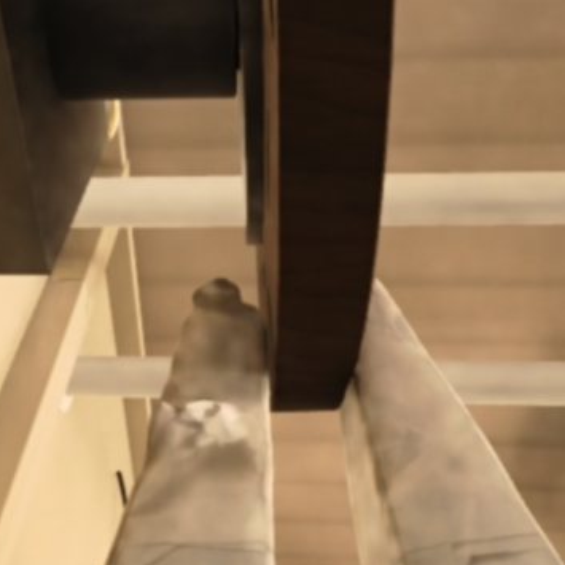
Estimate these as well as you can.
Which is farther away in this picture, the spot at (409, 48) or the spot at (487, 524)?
spot at (409, 48)
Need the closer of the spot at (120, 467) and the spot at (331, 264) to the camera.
spot at (331, 264)
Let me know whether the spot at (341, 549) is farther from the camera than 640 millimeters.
Yes
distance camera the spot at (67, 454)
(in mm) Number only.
605
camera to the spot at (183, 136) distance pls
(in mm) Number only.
707
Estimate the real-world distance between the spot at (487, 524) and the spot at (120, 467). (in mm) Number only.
801
